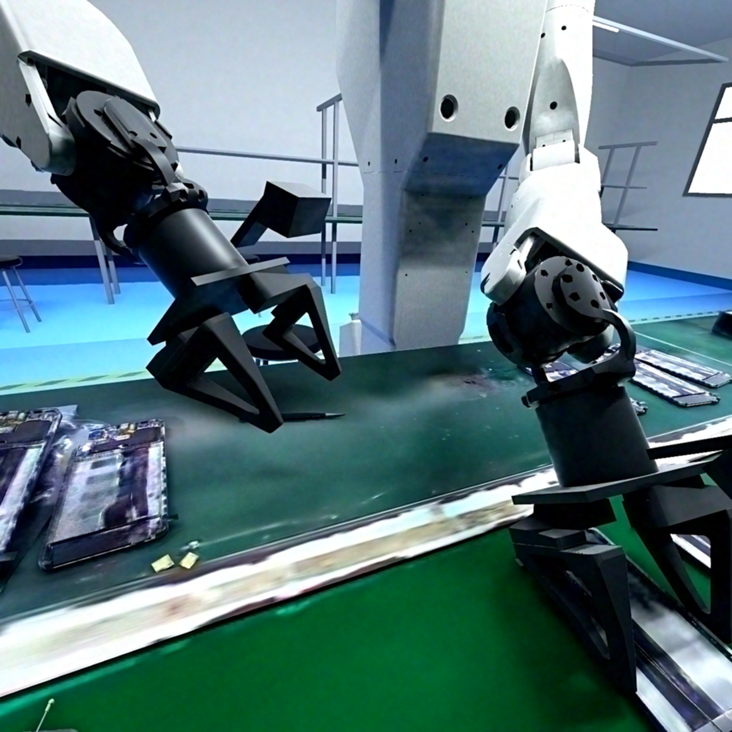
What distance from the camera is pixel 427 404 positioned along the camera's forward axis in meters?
0.479

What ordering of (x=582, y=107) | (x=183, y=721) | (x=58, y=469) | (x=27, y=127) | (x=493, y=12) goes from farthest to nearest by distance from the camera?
1. (x=582, y=107)
2. (x=493, y=12)
3. (x=58, y=469)
4. (x=27, y=127)
5. (x=183, y=721)

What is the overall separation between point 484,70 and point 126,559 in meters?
0.709

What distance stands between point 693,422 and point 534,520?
37.1 cm

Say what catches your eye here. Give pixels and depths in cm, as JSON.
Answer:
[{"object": "rectangular electronic assembly", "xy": [96, 510], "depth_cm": 29.3}]

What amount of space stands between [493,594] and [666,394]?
17.02 inches

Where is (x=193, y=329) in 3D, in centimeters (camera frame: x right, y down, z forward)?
(-10.4, -2.2, 23.1)

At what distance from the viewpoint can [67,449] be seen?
350mm

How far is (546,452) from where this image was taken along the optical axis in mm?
400

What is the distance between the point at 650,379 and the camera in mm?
573

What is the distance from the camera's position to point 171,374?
0.780 ft

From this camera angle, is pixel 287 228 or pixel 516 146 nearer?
pixel 287 228

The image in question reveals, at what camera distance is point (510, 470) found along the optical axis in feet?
1.214

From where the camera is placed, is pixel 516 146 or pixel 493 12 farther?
pixel 516 146

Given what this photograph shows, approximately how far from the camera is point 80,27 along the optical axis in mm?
272

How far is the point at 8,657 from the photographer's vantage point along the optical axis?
203 mm

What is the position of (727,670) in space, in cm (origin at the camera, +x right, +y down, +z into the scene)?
(20.3, 17.1, 21.6)

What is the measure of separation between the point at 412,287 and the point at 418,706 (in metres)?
0.612
